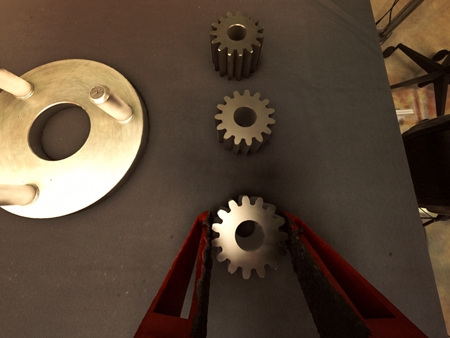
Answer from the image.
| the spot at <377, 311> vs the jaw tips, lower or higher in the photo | Lower |
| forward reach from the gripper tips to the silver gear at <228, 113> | 2.5 centimetres |
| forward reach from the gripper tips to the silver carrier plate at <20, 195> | 0.7 centimetres |
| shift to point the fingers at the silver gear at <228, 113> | Left 1.1 centimetres / up 6.7 centimetres |
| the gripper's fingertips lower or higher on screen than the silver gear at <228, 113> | Lower |
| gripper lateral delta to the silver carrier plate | Left 15.5 centimetres |
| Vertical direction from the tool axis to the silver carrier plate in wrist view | Up |
